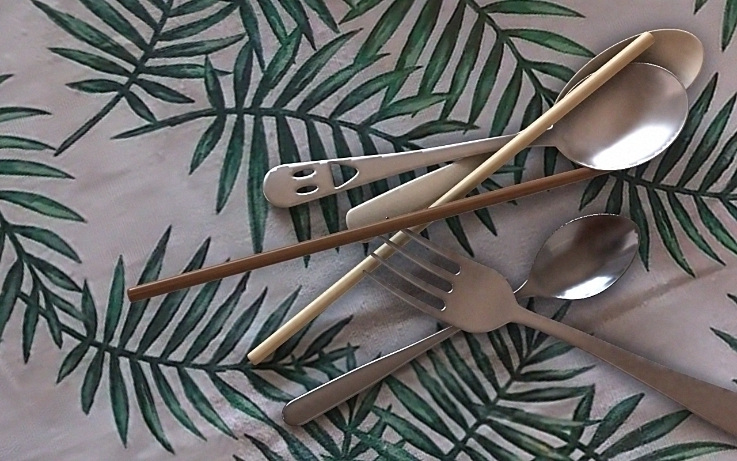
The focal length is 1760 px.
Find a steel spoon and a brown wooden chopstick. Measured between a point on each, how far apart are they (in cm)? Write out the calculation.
Steel spoon: pixel (607, 255), depth: about 69.7 cm
Brown wooden chopstick: pixel (136, 292), depth: about 64.5 cm
Offset in the image plane: about 18.0 cm
Depth offset = 69.7 - 64.5 = 5.2 cm
Total distance = sqrt(offset in the image plane^2 + depth offset^2) = sqrt(18.0^2 + 5.2^2) = 18.7 cm
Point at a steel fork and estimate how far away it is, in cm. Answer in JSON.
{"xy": [484, 302], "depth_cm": 69.2}
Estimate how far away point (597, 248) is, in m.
0.70
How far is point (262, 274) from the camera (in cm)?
69.5
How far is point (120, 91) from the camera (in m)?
0.71
